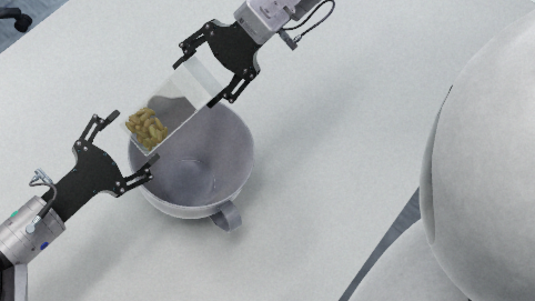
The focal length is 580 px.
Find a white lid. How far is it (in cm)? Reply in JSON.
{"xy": [203, 81], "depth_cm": 72.6}
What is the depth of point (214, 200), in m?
1.031
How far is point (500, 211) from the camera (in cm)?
26.8
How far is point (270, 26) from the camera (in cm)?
55.2
